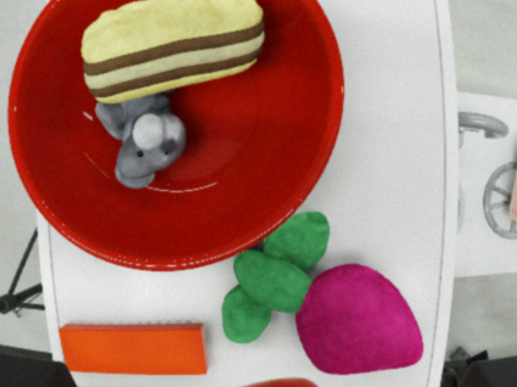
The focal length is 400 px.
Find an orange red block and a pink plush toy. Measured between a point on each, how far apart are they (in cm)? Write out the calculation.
Orange red block: pixel (90, 342), depth: about 21.6 cm
Pink plush toy: pixel (360, 317), depth: about 18.7 cm
Gap across the image: about 15.3 cm
Depth gap = 21.6 - 18.7 = 2.9 cm
Distance = sqrt(gap across the image^2 + depth gap^2) = sqrt(15.3^2 + 2.9^2) = 15.6 cm
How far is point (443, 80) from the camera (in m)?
0.21
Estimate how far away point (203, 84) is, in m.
0.21
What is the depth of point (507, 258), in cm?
59.3
